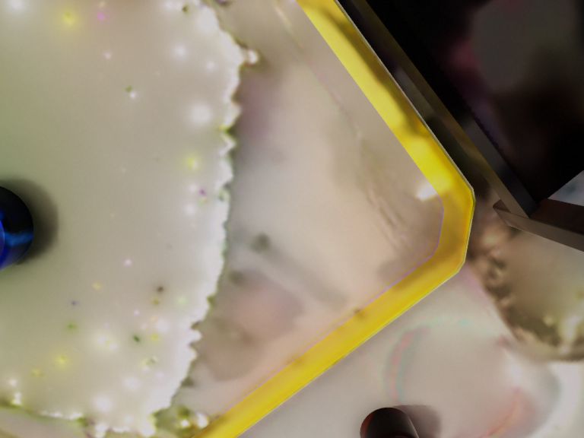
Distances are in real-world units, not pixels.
### How far apart, point to point, are point [509, 130] and point [137, 168]?
16 cm

### Checking: how far is point [323, 22] from point [424, 317]?
15 cm

### Quick one: depth of point [137, 168]?
23 cm

### depth of point [274, 30]
22 cm

### How far off is point [424, 317] from whoever took this picture?
26 cm

